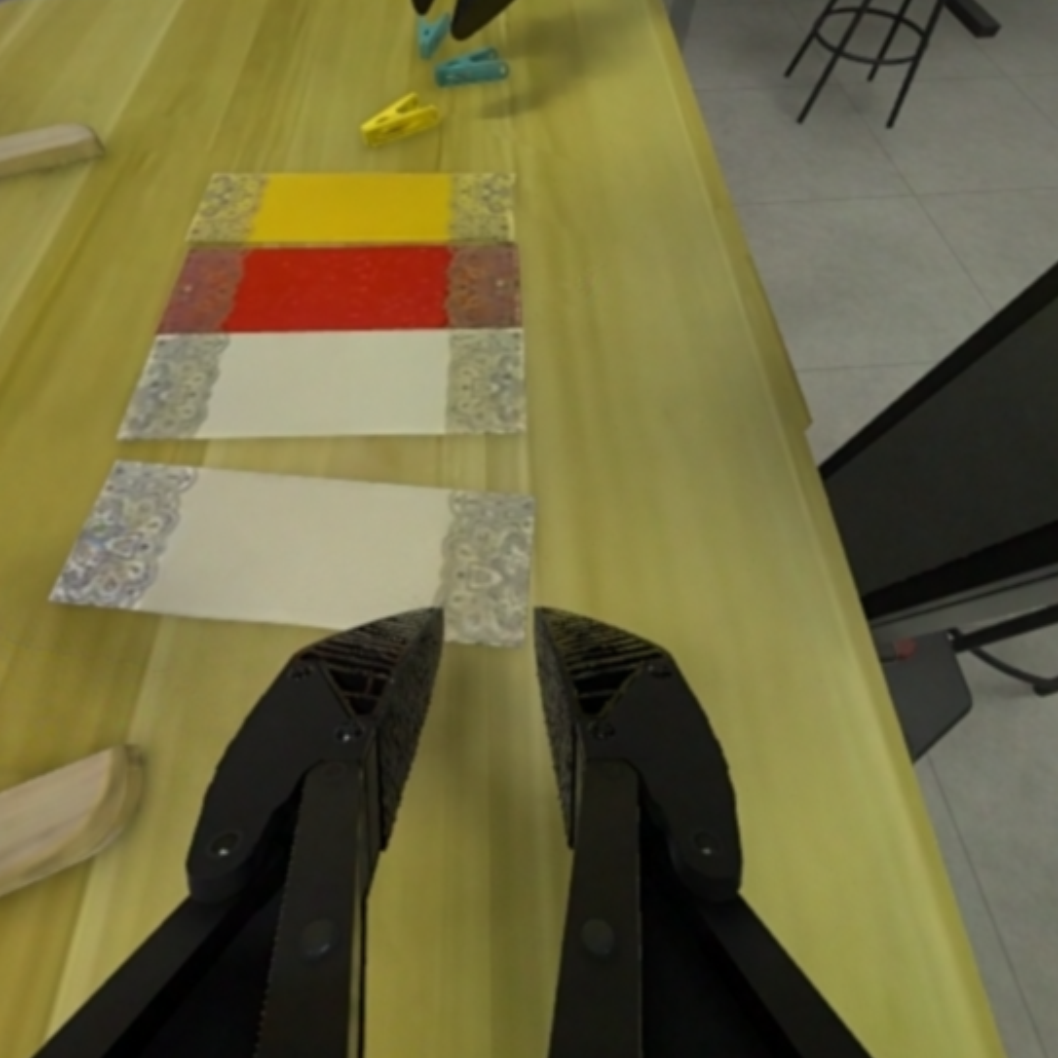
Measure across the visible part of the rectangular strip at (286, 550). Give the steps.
True size ~ 20.6 cm
Opposite edges: (80, 533), (529, 572)
Size in the image = sqrt((529 - 80)**2 + (572 - 533)**2) = 451 px
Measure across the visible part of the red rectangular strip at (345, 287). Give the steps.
True size ~ 20.7 cm
Opposite edges: (171, 291), (519, 285)
Size in the image = sqrt((519 - 171)**2 + (291 - 285)**2) = 348 px
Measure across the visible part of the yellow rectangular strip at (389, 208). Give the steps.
True size ~ 20.7 cm
Opposite edges: (199, 208), (511, 208)
Size in the image = 511 - 199 = 312 px
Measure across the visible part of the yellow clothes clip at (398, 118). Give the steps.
True size ~ 5.5 cm
Opposite edges: (362, 131), (432, 106)
Size in the image = sqrt((432 - 362)**2 + (131 - 106)**2) = 74 px
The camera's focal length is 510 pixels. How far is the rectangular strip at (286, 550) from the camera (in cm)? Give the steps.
Distance from the camera = focal length * true size / size in the image = 510 * 20.6 / 451 = 23.3 cm
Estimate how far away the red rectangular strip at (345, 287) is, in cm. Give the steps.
Distance from the camera = focal length * true size / size in the image = 510 * 20.7 / 348 = 30.3 cm
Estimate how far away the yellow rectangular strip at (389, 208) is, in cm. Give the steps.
Distance from the camera = focal length * true size / size in the image = 510 * 20.7 / 312 = 33.8 cm
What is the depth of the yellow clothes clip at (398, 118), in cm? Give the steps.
Distance from the camera = focal length * true size / size in the image = 510 * 5.5 / 74 = 37.9 cm
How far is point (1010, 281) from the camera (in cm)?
132.0
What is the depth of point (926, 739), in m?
0.60
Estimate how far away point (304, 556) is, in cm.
22.6
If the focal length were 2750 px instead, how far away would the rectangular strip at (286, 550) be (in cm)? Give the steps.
Distance from the camera = focal length * true size / size in the image = 2750 * 20.6 / 451 = 125.6 cm
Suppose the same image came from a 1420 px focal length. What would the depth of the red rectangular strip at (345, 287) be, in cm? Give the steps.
Distance from the camera = focal length * true size / size in the image = 1420 * 20.7 / 348 = 84.5 cm
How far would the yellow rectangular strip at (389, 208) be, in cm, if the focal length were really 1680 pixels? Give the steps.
Distance from the camera = focal length * true size / size in the image = 1680 * 20.7 / 312 = 111.5 cm
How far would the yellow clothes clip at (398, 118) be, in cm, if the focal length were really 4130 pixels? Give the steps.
Distance from the camera = focal length * true size / size in the image = 4130 * 5.5 / 74 = 307.0 cm
